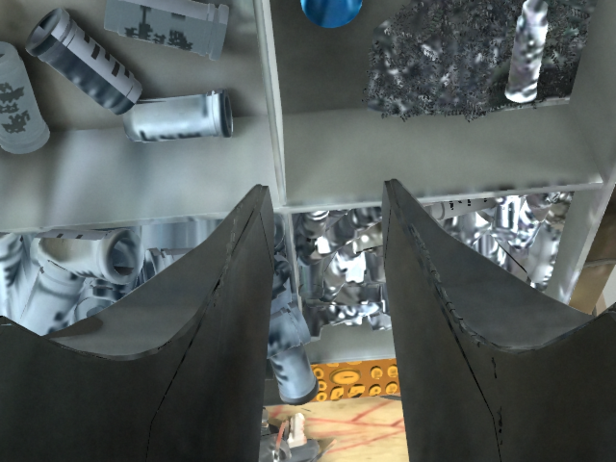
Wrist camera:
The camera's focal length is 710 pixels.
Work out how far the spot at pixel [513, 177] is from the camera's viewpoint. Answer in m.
0.198 m
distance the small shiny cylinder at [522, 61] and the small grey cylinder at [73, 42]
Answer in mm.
119 mm
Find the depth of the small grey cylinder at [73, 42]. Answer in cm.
18.5 cm
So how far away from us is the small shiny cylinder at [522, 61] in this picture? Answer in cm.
19.2 cm
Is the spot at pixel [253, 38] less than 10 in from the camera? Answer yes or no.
yes
